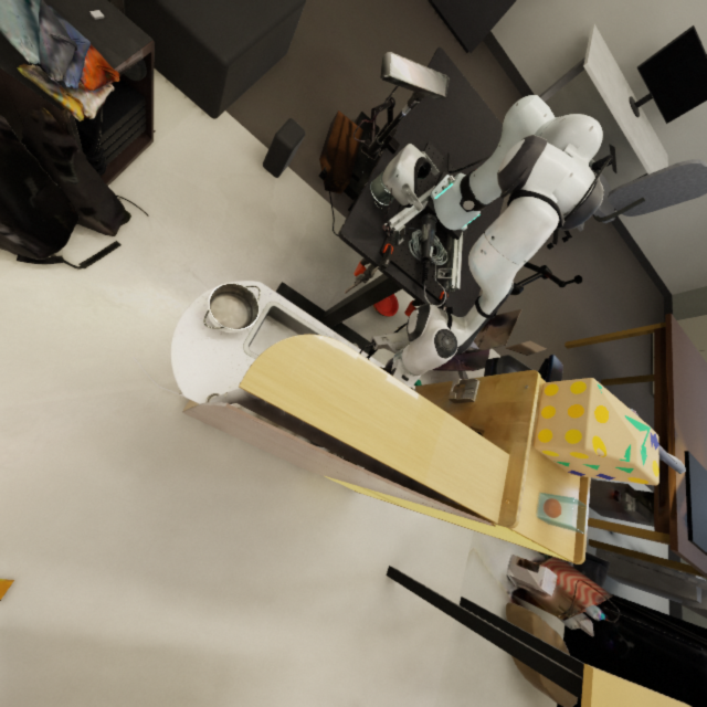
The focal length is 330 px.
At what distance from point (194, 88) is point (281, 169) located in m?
0.476

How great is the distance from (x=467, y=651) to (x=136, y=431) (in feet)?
6.775

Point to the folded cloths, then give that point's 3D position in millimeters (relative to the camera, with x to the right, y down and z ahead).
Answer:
[91,82], at (-723, -747, 900)

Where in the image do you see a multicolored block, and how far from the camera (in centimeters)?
(570, 408), 75.6 centimeters

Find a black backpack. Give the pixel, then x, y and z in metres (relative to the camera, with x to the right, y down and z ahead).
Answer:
[78,170], at (-0.857, -0.571, 1.020)

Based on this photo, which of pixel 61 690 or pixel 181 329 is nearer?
pixel 181 329

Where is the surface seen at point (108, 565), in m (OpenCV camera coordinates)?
(-0.826, 0.714, 1.103)

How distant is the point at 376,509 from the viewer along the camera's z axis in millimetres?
1671

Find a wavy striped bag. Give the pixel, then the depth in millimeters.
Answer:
(573, 589), 1931 millimeters

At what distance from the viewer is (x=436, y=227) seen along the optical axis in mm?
1206

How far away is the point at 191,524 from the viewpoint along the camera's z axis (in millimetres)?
1247

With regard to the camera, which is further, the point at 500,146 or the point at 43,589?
the point at 43,589

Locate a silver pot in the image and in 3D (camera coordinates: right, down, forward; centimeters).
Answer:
(238, 308), at (-32.4, -12.6, 91.7)

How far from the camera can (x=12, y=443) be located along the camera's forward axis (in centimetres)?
103.7

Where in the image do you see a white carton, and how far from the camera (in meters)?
(533, 574), 1.973 meters

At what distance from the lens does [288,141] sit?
4.981 feet

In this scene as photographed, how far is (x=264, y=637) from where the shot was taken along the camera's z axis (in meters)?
1.304

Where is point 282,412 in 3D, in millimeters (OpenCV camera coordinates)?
(-135, 112, 618)

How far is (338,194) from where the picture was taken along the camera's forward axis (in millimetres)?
1923

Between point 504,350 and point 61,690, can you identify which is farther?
point 504,350

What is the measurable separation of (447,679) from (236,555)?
1.375m

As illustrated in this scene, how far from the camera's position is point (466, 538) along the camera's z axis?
1.953m

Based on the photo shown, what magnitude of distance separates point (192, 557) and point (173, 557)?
0.065m
